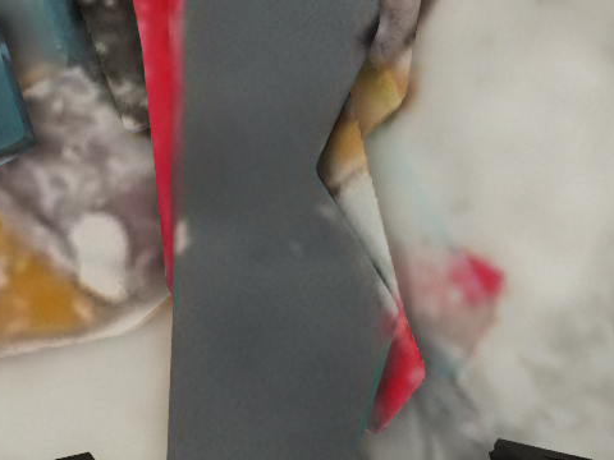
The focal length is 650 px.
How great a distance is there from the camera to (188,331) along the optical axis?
140 millimetres

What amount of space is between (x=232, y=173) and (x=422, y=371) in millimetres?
62

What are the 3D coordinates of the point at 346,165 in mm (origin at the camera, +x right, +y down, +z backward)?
(9, -15, -152)

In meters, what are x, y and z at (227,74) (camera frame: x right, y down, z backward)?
(-0.018, -0.035, -0.148)

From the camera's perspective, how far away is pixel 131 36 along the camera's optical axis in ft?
0.510

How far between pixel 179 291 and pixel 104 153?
4.1 centimetres

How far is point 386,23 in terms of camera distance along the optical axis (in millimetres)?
165

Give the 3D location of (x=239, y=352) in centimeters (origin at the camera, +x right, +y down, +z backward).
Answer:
(-1.5, 2.6, -14.0)

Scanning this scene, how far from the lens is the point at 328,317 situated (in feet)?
0.472

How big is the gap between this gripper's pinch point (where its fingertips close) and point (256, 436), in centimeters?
2.2

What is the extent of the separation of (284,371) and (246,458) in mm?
20

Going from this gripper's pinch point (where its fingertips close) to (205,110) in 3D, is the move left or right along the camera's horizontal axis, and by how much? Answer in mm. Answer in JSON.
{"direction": "left", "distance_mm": 22}

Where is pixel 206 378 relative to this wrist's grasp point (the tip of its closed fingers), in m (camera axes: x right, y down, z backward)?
(-0.020, -0.013, -0.019)

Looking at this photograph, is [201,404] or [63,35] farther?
[63,35]

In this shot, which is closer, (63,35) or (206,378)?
(206,378)

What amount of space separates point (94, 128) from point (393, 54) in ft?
0.249

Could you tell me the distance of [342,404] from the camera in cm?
14.2

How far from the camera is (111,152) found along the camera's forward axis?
155 millimetres

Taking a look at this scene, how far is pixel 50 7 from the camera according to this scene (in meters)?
0.164

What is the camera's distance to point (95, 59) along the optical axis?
0.161 m

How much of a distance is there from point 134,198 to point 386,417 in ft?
0.252

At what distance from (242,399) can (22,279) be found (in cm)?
5.8

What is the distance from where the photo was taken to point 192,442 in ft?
0.453
